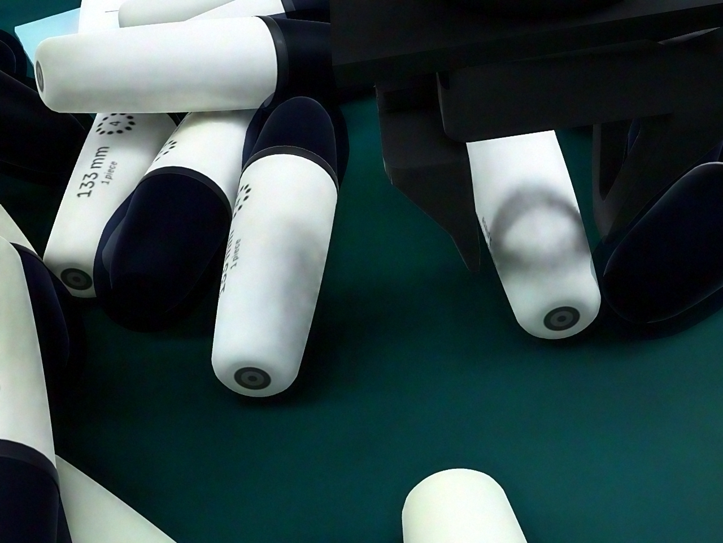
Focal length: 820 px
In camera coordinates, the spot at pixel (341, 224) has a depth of 32 centimetres.
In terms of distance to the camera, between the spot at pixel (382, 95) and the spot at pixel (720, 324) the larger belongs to the spot at pixel (720, 324).
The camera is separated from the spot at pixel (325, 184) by 29 centimetres.
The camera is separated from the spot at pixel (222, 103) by 32 centimetres.
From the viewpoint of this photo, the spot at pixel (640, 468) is 22 centimetres away.
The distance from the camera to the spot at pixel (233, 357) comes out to 24 centimetres.
